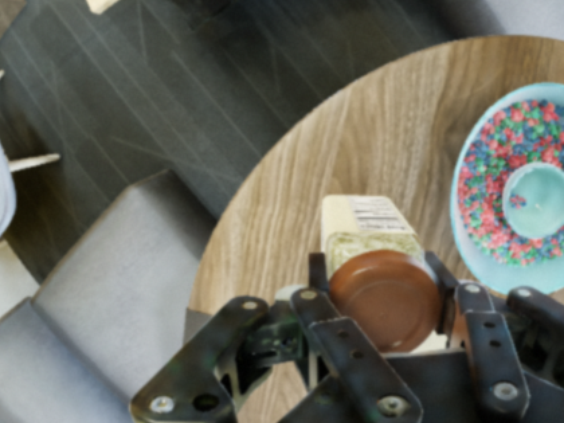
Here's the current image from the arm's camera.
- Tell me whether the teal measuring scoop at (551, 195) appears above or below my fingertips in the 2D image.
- In the 2D image, the teal measuring scoop at (551, 195) is above the fingertips.
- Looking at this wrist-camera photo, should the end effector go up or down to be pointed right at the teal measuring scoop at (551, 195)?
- Up, toward the teal measuring scoop.
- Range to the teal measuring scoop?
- 271 mm, roughly.
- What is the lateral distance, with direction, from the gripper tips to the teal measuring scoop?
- About 178 mm to the right, I think.
